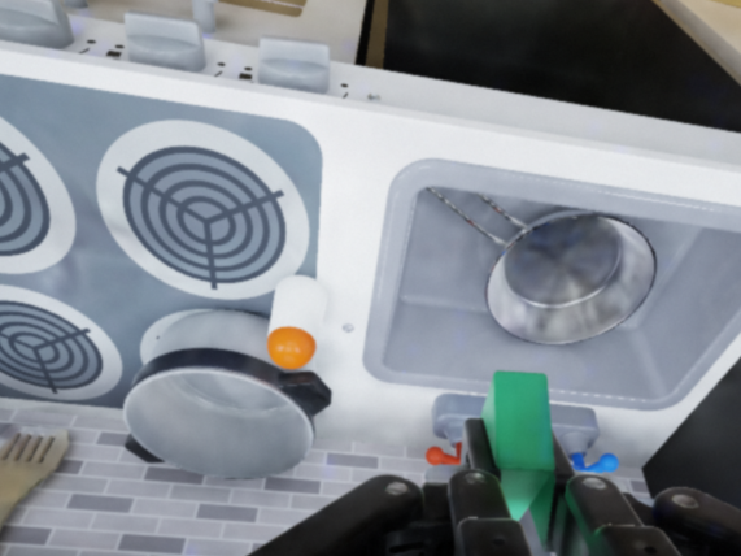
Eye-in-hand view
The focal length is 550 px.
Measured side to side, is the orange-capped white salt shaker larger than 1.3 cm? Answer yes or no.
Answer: Yes
